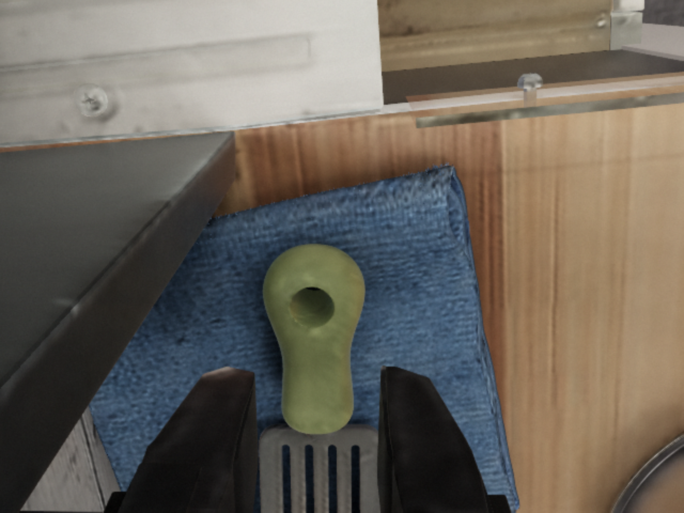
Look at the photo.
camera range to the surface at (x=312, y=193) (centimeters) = 16.5
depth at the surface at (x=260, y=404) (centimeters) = 18.4
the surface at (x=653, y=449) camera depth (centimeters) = 19.4
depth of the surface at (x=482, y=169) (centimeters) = 16.7
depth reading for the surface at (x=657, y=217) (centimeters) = 17.1
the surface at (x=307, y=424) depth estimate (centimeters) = 16.4
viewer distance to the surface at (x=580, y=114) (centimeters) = 16.2
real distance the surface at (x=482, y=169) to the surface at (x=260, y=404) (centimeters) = 8.4
